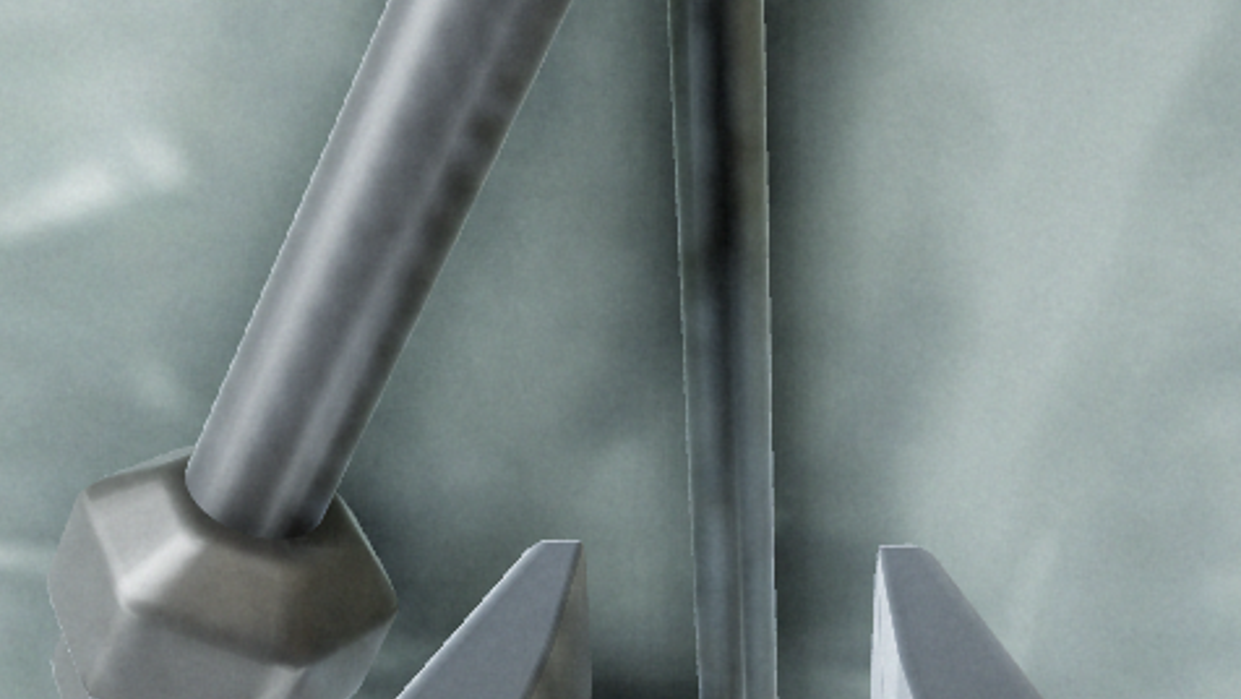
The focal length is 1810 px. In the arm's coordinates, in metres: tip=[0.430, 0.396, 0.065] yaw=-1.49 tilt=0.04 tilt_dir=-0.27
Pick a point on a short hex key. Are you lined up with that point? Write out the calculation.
Short hex key: pixel (707, 228)
Spot straight below the gripper: (731, 551)
Gap right in the picture ≈ -0.001 m
Gap up in the picture ≈ 0.024 m
Picture right, in the arm's axes = (cos(yaw), sin(yaw)) = (cos(-1.49), sin(-1.49)) = (0.081, -0.997)
Picture up, in the arm's axes = (-sin(yaw), cos(yaw)) = (0.997, 0.081)
Move = gap right × picture right + gap up × picture up = -0.001 × (0.081, -0.997) + 0.024 × (0.997, 0.081) = (0.024, 0.003) m
Goal = tip + move = (0.430, 0.396) + (0.024, 0.003) = (0.454, 0.399) m
Length of the move = √(0.024² + 0.003²) = 0.024 m
Lined up (within 0.02 m)? 0.024 ≥ 0.02, so no
